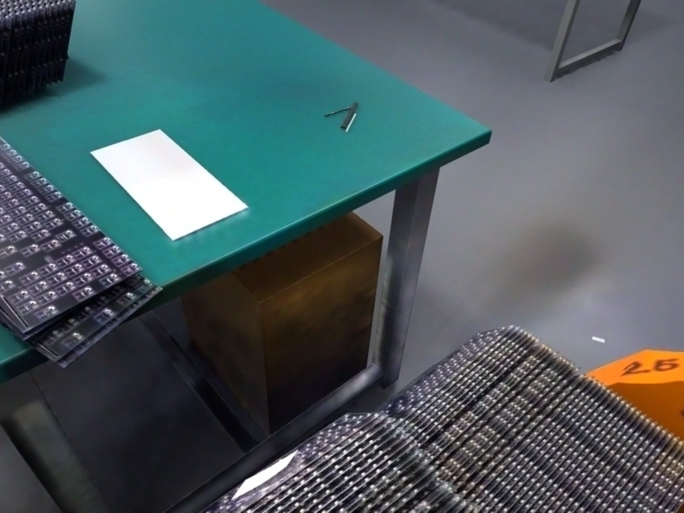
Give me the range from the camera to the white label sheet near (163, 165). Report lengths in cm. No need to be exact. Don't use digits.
seventy-nine centimetres
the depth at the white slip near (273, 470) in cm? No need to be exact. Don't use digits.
seventy-four centimetres
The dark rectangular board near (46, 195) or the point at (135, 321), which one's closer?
the dark rectangular board near (46, 195)
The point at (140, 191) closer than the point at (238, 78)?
yes
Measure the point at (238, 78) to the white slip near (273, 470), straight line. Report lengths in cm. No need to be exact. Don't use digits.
sixty-five centimetres
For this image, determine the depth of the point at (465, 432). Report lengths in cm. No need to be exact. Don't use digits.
ninety centimetres
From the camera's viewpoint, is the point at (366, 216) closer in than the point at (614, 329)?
no
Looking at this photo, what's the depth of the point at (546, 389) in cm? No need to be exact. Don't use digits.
ninety-four centimetres
